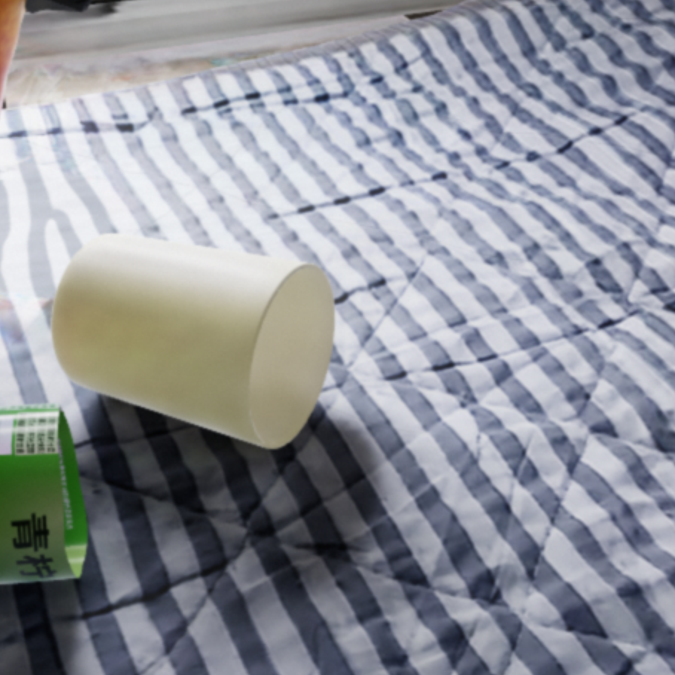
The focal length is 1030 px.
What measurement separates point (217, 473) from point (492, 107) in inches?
14.36

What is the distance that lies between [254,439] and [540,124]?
1.154 ft

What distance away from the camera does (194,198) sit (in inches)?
22.75

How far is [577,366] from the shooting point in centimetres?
45.6

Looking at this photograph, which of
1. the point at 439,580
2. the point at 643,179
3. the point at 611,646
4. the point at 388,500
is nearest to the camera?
the point at 611,646

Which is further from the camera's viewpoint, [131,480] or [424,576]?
[131,480]

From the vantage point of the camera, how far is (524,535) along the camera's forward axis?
37.7 centimetres

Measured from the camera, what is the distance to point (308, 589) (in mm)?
356

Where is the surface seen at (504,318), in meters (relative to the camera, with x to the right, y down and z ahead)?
(0.078, -0.008, 0.485)

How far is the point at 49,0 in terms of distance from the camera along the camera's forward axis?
354 mm

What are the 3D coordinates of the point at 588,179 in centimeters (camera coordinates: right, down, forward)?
(14.3, -9.0, 59.9)

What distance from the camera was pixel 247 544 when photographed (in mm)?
373

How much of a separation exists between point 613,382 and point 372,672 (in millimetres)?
184

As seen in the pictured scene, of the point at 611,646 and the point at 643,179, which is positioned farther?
the point at 643,179

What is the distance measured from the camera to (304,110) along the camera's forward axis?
664mm

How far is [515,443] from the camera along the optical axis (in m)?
0.417

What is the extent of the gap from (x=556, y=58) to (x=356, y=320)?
1.026ft
